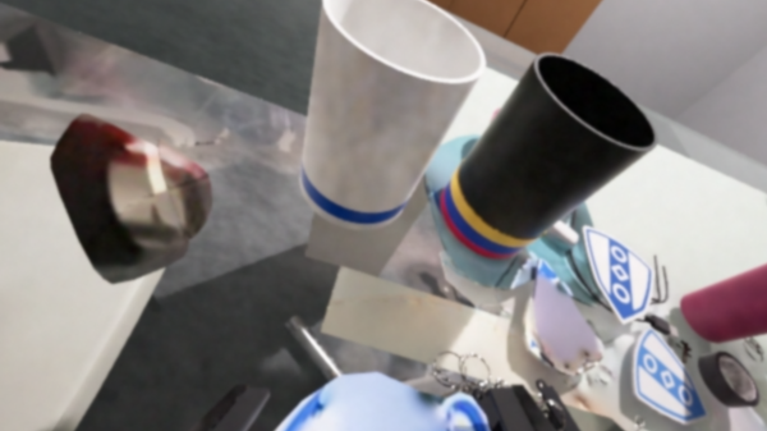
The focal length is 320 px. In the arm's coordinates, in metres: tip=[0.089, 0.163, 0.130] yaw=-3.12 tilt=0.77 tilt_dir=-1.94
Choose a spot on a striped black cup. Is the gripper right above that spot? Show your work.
Striped black cup: pixel (549, 159)
Going straight down, the gripper lands at: (336, 414)
Gap right in the picture ≈ 0.104 m
Gap up in the picture ≈ 0.142 m
Picture right, in the arm's axes = (cos(yaw), sin(yaw)) = (cos(-3.12), sin(-3.12)) = (-1.000, -0.022)
Picture up, in the arm's axes = (-sin(yaw), cos(yaw)) = (0.022, -1.000)
Move = gap right × picture right + gap up × picture up = 0.104 × (-1.000, -0.022) + 0.142 × (0.022, -1.000) = (-0.101, -0.144) m
Target = tip + move = (0.089, 0.163) + (-0.101, -0.144) = (-0.012, 0.019) m
Length of the move = √((-0.101)² + (-0.144)²) = 0.176 m
Lined up (within 0.02 m)? 0.176 ≥ 0.02, so no
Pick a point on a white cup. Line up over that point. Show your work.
White cup: pixel (389, 41)
Going straight down, the gripper lands at: (336, 414)
Gap right in the picture ≈ -0.011 m, ignoring height (the point only appears right of the landing spot because of the viewpoint)
Gap up in the picture ≈ 0.234 m
Picture right, in the arm's axes = (cos(yaw), sin(yaw)) = (cos(-3.12), sin(-3.12)) = (-1.000, -0.022)
Picture up, in the arm's axes = (-sin(yaw), cos(yaw)) = (0.022, -1.000)
Move = gap right × picture right + gap up × picture up = -0.011 × (-1.000, -0.022) + 0.234 × (0.022, -1.000) = (0.016, -0.234) m
Target = tip + move = (0.089, 0.163) + (0.016, -0.234) = (0.105, -0.071) m
Length of the move = √(0.016² + (-0.234)²) = 0.235 m
Already lined up (within 0.02 m)? 0.235 ≥ 0.02, so no
